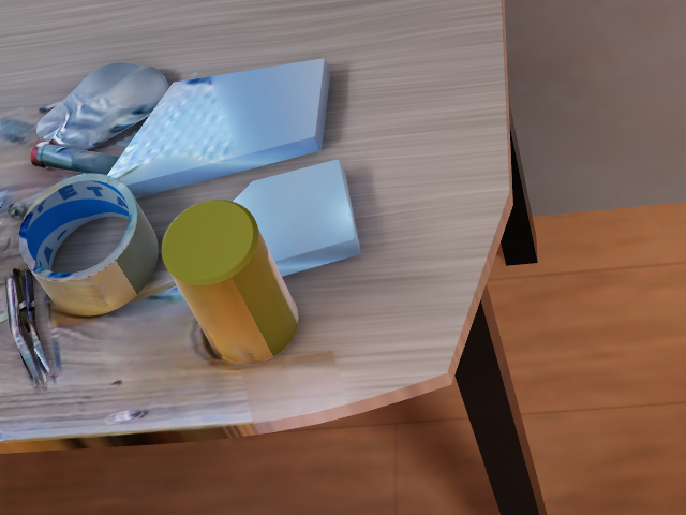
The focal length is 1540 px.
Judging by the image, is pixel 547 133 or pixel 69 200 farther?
pixel 547 133

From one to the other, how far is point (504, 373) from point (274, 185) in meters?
0.34

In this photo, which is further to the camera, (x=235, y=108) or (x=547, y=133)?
(x=547, y=133)

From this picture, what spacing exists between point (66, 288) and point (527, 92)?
0.81 m

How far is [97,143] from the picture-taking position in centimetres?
121.1

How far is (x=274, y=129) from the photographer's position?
45.90 inches

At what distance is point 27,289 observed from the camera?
1160 mm

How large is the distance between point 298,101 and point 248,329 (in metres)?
0.21

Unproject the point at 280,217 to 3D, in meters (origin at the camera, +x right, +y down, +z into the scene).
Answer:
(-0.046, -0.029, 1.120)

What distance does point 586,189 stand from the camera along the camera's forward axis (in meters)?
1.93

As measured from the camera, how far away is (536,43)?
1.69 m

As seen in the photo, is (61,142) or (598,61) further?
(598,61)

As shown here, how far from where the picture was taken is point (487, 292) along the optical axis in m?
1.29

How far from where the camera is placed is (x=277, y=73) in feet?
3.92

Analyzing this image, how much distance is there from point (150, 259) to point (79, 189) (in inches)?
2.98

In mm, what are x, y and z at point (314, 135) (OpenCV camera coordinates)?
(-21, -91, 1155)

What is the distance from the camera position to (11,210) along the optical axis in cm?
120.0
